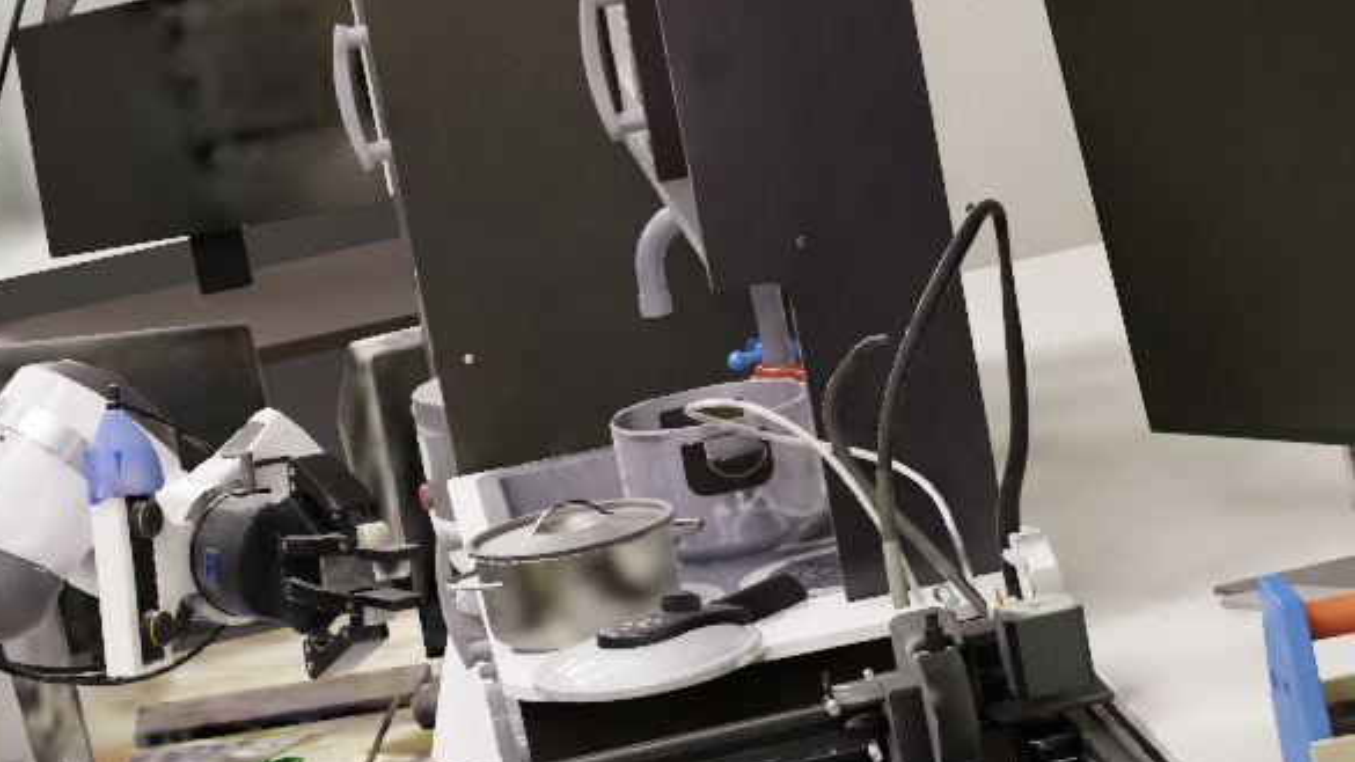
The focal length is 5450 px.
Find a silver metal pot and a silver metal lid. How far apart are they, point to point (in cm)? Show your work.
Silver metal pot: pixel (621, 587), depth ≈ 307.1 cm
Silver metal lid: pixel (566, 538), depth ≈ 308.7 cm
Gap across the image ≈ 4.2 cm
Depth gap = 308.7 − 307.1 = 1.6 cm
Straight-line distance = √(gap across the image² + depth gap²) = √(4.2² + 1.6²) = 4.5 cm
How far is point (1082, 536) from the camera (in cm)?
330.6
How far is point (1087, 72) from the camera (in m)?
3.129
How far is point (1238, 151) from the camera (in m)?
3.047
